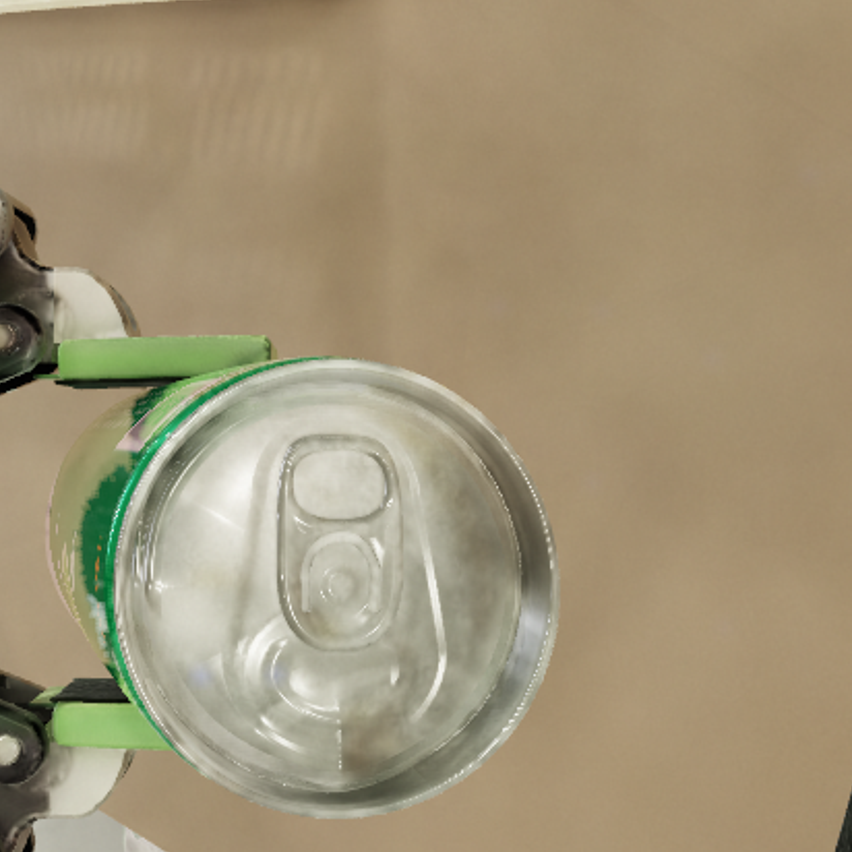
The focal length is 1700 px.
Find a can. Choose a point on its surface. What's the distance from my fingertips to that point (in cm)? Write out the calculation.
Where the fingertips would meet: at (168, 685), depth ≈ 11.8 cm
Can: at (396, 654), depth ≈ 19.0 cm
Forward = object depth - fingertip depth = 19.0 - 11.8 = 7.2 cm
Right of the fingertips ≈ 2.5 cm
Down from the fingertips ≈ 1.3 cm
Straight-line distance = √(forward² + right² + down²) = √(7.2² + 2.5² + 1.3²) = 7.7 cm
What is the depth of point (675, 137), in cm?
47.8
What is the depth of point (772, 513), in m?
0.46
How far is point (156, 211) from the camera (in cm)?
68.4
